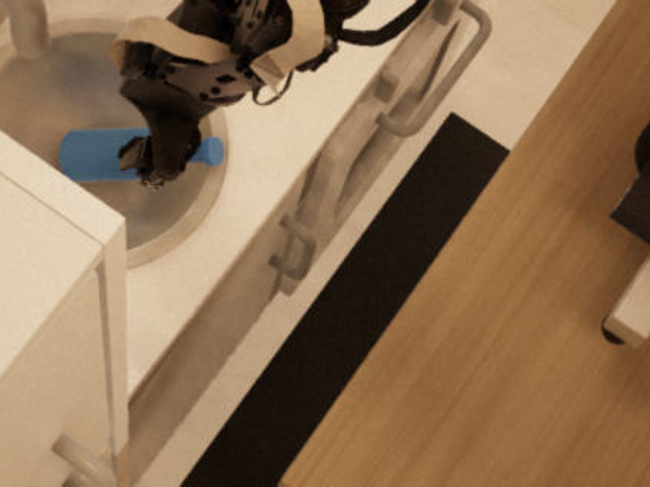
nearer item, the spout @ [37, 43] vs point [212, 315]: The spout @ [37, 43].
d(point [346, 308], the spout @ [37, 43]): 0.64 meters.
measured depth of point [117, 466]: 0.90 meters.
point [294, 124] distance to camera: 0.93 meters.
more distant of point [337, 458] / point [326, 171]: Point [326, 171].
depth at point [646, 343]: 0.82 meters.
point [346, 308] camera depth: 1.41 meters.
